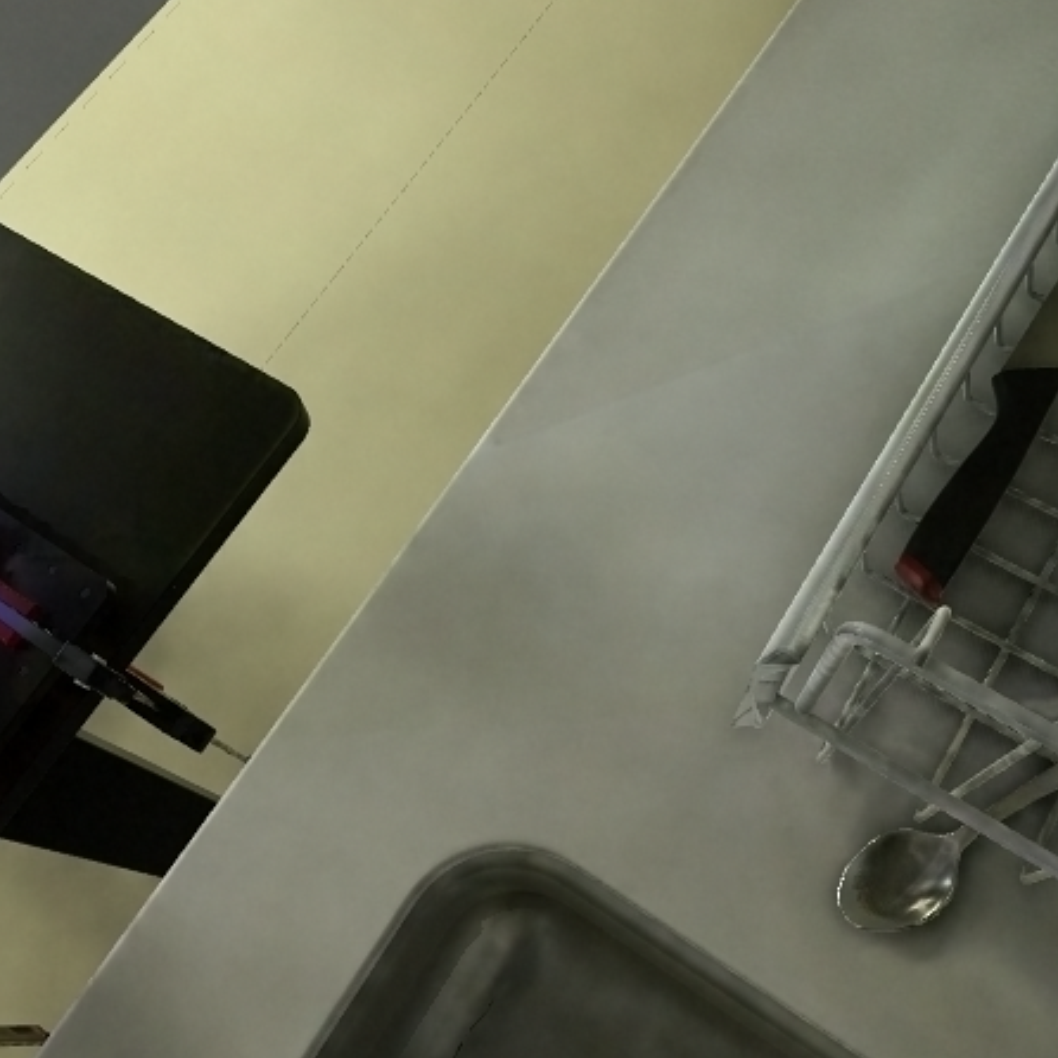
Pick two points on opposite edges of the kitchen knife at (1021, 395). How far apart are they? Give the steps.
Real size ≈ 2.9 cm
Edge pixels: (991, 380), (1049, 410)
Size in the image = √((1049 - 991)² + (410 - 380)²) = 65 px
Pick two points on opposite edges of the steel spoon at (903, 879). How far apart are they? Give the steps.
Real size ≈ 4.6 cm
Edge pixels: (840, 882), (957, 877)
Size in the image = √((957 - 840)² + (882 - 877)²) = 117 px
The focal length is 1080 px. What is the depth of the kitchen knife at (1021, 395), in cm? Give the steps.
Depth = focal length × real size / size in the image = 1080 × 2.9 / 65 = 48.2 cm
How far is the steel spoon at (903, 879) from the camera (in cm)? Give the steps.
Depth = focal length × real size / size in the image = 1080 × 4.6 / 117 = 42.5 cm
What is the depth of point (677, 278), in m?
0.57
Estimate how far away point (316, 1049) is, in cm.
45.7
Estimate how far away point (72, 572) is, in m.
0.58
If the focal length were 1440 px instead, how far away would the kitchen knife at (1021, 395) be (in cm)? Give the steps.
Depth = focal length × real size / size in the image = 1440 × 2.9 / 65 = 64.2 cm
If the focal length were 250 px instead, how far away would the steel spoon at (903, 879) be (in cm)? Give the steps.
Depth = focal length × real size / size in the image = 250 × 4.6 / 117 = 9.8 cm
